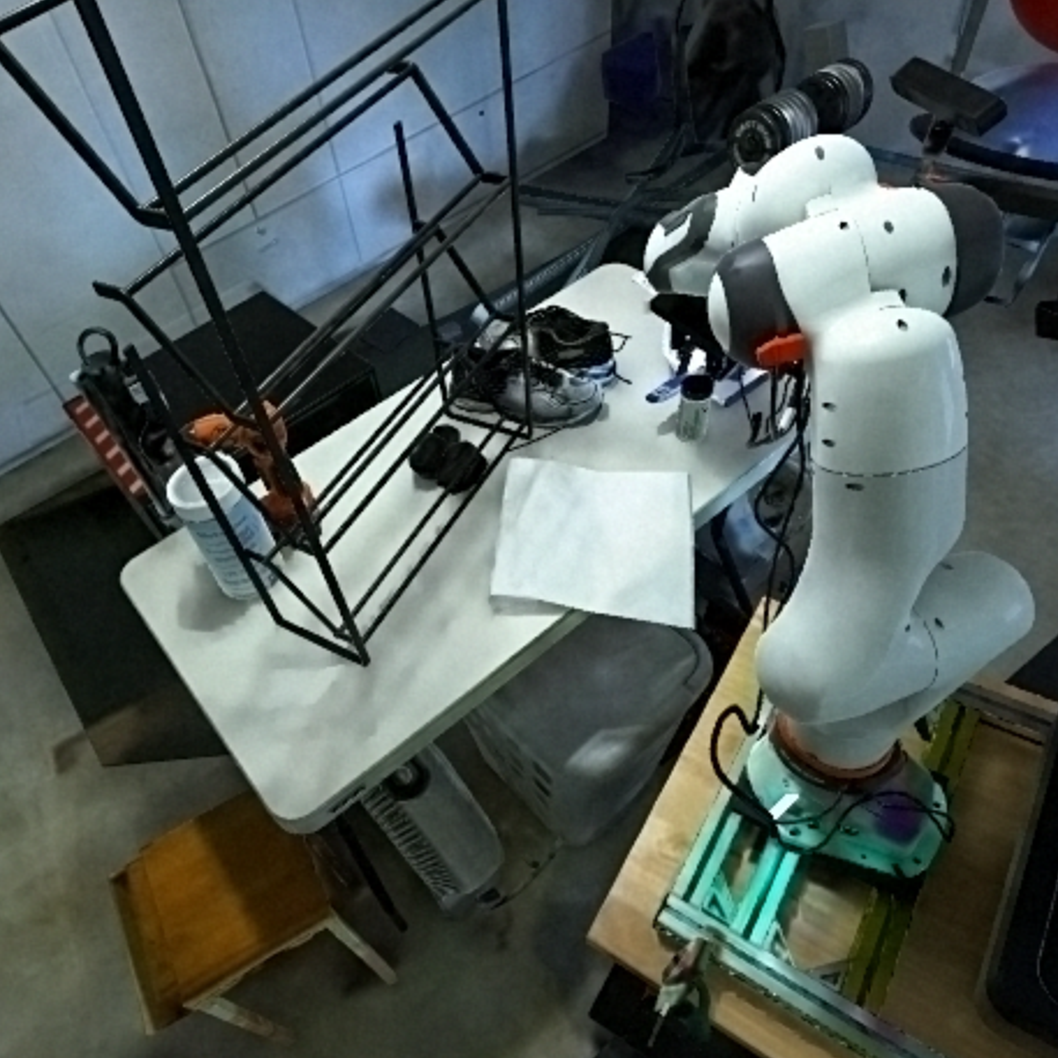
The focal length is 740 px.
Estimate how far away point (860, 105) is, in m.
1.475
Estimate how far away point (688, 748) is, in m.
1.067
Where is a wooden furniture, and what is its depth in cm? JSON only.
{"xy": [216, 931], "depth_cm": 120.5}
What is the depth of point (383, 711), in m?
1.025
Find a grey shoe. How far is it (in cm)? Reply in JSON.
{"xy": [549, 408], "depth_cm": 128.5}
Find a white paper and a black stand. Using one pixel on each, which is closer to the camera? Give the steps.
White paper: pixel (579, 538), depth ≈ 113.9 cm
Black stand: pixel (84, 3), depth ≈ 45.9 cm
Compare the depths: 45.9 < 113.9
Answer: black stand
